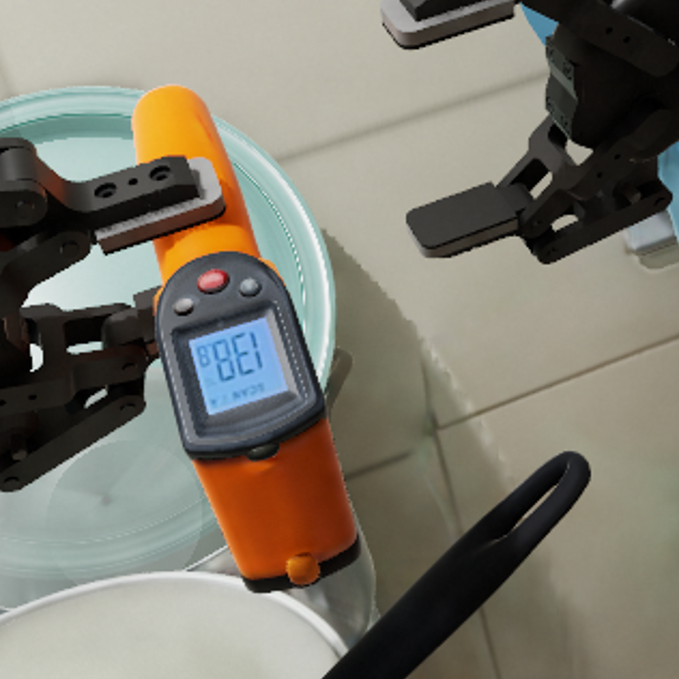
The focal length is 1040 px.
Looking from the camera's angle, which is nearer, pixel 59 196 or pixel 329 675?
pixel 59 196

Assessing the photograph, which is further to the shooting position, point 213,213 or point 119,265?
point 119,265

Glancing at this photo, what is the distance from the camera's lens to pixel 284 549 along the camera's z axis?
11.60 inches

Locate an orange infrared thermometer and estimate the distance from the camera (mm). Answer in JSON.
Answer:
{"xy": [205, 340], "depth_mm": 280}

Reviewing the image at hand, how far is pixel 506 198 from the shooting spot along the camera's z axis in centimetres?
39.0

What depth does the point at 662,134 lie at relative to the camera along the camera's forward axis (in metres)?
0.377

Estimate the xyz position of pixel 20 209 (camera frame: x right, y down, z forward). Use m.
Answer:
(-0.084, -0.034, 0.273)

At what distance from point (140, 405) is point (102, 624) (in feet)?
0.877

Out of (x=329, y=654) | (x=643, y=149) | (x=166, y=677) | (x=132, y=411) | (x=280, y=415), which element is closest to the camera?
(x=280, y=415)

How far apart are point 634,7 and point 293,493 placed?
0.628 ft

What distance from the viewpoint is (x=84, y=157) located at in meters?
0.751

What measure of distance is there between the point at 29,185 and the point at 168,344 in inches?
2.18

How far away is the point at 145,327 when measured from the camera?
1.083 feet

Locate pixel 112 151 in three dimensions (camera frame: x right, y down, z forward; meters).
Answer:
(-0.165, -0.137, 0.753)

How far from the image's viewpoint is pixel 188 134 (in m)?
0.324

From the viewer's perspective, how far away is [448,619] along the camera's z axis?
0.414 meters

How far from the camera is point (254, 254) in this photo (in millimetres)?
299

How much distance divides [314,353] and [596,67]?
0.385 meters
